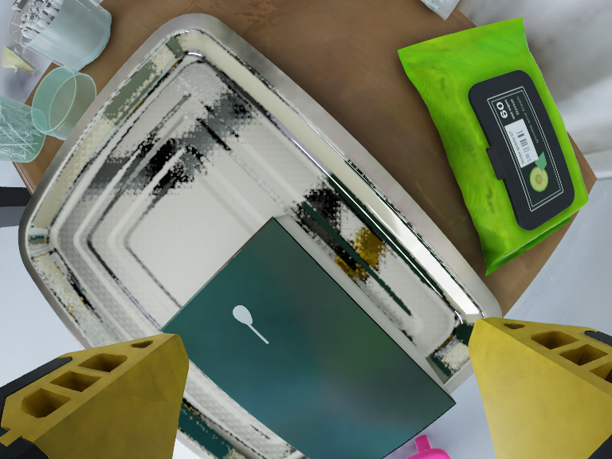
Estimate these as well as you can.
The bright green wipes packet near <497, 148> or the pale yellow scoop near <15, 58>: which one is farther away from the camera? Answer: The pale yellow scoop is deeper.
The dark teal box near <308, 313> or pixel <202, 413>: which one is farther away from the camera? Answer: Pixel <202, 413> is deeper.
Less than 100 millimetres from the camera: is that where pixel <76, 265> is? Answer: No
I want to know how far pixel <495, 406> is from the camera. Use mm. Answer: Maybe 71 millimetres.
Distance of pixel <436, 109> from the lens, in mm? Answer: Maybe 192 millimetres.
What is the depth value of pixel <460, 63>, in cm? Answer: Looks like 17.6 centimetres.
